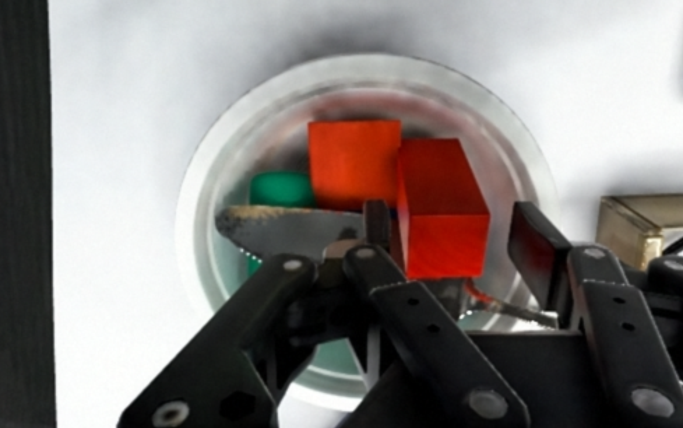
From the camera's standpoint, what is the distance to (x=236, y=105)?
172 mm

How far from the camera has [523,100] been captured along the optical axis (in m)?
0.22

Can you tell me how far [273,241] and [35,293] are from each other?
1.23 m

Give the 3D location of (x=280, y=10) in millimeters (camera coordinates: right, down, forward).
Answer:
(-26, -95, 216)

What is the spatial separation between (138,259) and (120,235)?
0.02m

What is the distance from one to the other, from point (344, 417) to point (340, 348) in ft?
0.27

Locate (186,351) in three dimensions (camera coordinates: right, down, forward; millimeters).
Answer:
(-27, 24, 89)

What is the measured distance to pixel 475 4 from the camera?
209 millimetres

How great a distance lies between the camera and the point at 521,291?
0.20 m

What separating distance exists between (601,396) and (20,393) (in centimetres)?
155.2

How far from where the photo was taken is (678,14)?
0.20 meters

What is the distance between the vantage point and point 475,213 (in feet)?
0.52

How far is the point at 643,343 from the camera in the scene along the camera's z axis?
0.08m

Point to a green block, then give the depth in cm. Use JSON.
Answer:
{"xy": [285, 189], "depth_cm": 20.3}

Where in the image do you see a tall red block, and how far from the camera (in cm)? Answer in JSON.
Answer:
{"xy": [447, 245], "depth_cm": 16.7}

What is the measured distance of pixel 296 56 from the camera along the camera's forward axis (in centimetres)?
22.3
